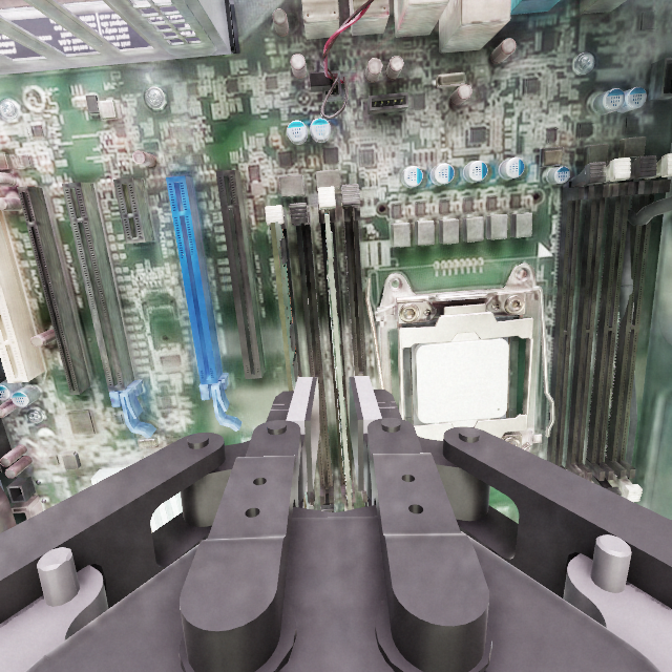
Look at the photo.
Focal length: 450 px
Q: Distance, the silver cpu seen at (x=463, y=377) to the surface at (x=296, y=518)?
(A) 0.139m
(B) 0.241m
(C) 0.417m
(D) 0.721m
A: (A)
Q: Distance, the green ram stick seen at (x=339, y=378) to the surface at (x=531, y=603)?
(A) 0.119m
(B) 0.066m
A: (A)
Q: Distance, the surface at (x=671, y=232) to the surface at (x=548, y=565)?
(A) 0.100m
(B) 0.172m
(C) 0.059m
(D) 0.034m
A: (B)
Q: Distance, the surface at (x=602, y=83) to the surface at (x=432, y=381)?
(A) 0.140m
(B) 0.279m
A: (A)
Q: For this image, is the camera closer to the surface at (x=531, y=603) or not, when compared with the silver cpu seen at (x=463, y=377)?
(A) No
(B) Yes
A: (B)
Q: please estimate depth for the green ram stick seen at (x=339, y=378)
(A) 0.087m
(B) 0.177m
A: (B)
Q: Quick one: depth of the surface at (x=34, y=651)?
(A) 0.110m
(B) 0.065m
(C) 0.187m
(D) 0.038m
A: (B)
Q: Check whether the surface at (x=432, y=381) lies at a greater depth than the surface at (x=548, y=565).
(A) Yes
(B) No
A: (A)
